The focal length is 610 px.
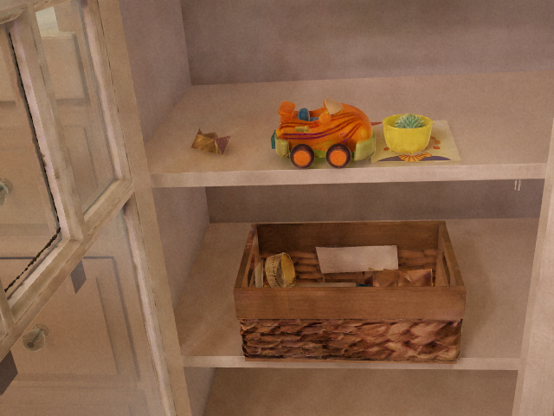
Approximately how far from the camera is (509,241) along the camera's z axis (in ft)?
3.562

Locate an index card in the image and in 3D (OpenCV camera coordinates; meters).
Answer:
(383, 255), at (0.163, 0.073, 0.931)

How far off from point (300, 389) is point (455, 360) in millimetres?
457

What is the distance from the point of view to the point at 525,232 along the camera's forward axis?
110.9 centimetres

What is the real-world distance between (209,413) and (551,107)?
80.0 centimetres

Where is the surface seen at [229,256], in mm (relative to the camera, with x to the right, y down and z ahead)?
(-86, 88, 1106)

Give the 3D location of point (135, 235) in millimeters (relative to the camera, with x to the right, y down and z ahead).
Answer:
(-159, 31, 678)

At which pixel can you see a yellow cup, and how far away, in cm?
[408, 137], 71.7 cm

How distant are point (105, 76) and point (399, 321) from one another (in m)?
0.470

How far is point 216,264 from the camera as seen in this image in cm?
108.3

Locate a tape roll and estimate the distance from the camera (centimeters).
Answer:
(277, 266), 89.6 centimeters

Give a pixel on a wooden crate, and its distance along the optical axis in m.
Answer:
[359, 317], 0.788 m

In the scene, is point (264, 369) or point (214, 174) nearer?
point (214, 174)

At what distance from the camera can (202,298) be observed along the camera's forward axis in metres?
0.992

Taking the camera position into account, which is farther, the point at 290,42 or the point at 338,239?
the point at 290,42

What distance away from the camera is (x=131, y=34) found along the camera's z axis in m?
0.790

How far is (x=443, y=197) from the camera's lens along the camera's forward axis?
1.155 metres

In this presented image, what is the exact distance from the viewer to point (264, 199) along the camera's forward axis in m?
1.193

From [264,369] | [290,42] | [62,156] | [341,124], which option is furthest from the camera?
[264,369]

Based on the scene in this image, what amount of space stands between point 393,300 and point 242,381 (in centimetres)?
55.4

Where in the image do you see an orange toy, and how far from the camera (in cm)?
(343, 134), 70.4 cm

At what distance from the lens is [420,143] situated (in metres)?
0.723
